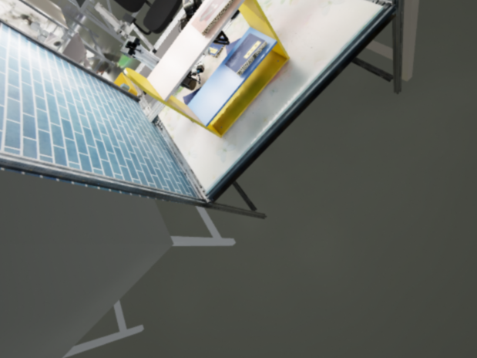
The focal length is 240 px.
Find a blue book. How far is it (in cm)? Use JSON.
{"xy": [246, 55], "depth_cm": 111.0}
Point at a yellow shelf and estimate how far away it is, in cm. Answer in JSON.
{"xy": [217, 109], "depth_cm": 114.3}
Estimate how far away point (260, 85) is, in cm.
121.0
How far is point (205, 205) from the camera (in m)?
1.256
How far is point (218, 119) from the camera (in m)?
1.304
